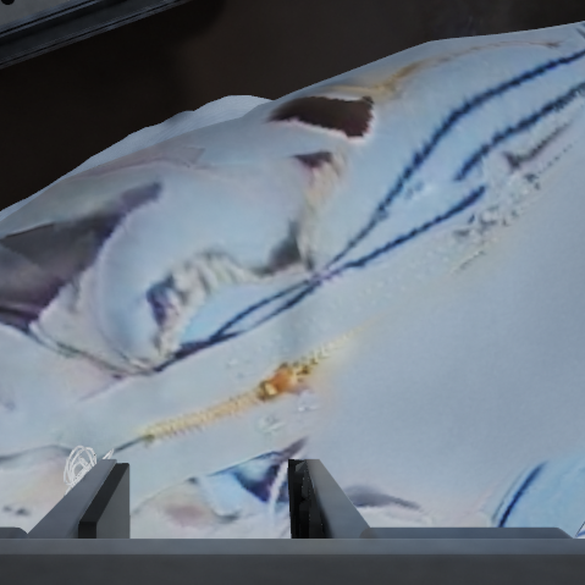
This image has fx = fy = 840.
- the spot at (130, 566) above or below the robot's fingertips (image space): below
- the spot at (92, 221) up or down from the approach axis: up
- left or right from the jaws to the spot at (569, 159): right
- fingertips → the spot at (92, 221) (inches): 3.4
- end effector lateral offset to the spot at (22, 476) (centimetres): 5.5 to the left
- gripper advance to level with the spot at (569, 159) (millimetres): 32
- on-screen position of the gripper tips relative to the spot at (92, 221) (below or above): below
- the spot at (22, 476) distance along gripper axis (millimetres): 52
